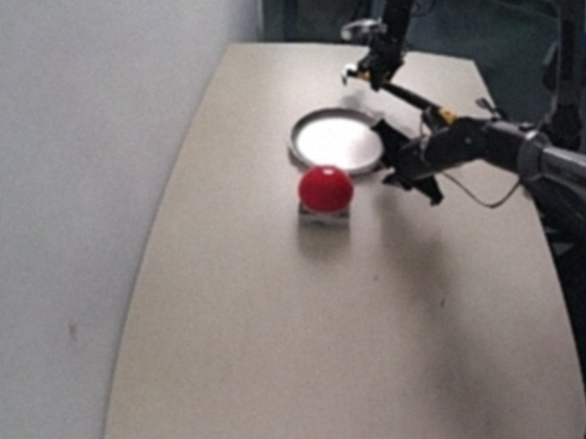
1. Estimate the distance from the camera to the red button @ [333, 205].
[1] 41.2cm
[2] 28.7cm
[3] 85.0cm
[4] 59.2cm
4
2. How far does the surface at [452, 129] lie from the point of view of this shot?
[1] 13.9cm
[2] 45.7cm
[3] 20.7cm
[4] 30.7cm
2
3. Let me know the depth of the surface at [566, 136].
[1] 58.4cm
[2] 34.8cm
1
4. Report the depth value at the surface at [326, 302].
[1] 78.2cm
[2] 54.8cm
2
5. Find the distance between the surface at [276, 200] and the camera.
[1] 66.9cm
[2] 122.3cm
1
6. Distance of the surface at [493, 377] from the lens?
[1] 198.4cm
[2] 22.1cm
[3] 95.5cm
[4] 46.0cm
4
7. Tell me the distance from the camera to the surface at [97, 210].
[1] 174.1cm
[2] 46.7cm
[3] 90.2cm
2
